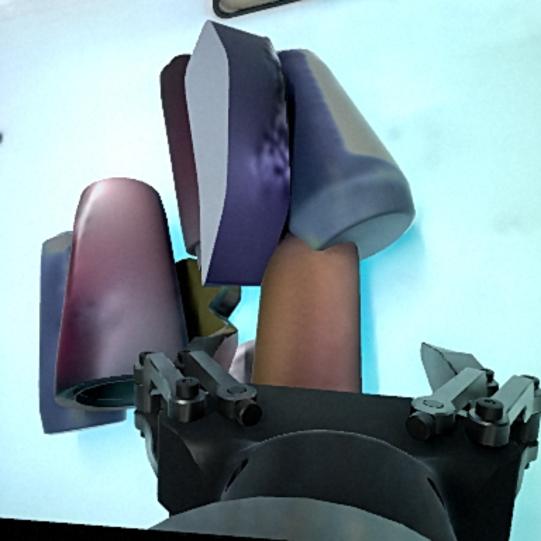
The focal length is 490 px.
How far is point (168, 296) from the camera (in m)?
0.224
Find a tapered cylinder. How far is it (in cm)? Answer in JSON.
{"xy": [321, 121], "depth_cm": 21.5}
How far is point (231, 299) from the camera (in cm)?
25.9
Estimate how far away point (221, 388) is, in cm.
13.3
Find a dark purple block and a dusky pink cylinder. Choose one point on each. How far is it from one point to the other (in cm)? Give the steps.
Dark purple block: pixel (250, 123), depth ≈ 20.1 cm
Dusky pink cylinder: pixel (113, 214), depth ≈ 23.3 cm
Difference across the image ≈ 7.5 cm
Depth difference = 23.3 - 20.1 = 3.2 cm
Straight-line distance = sqrt(difference across the image^2 + depth difference^2) = sqrt(7.5^2 + 3.2^2) = 8.2 cm
